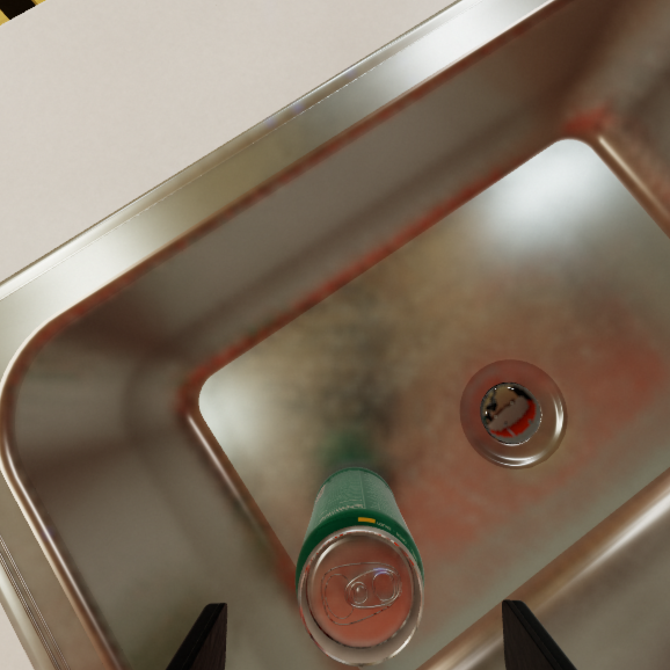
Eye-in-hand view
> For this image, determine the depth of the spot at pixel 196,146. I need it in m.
Looks like 0.166 m.
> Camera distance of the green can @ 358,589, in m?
Around 0.144 m.
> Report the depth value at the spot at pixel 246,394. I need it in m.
About 0.255 m from the camera.
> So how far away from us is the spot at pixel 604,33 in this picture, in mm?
It's 210 mm away.
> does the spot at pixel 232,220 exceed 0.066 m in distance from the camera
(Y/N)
Y
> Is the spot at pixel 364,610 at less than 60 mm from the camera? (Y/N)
N
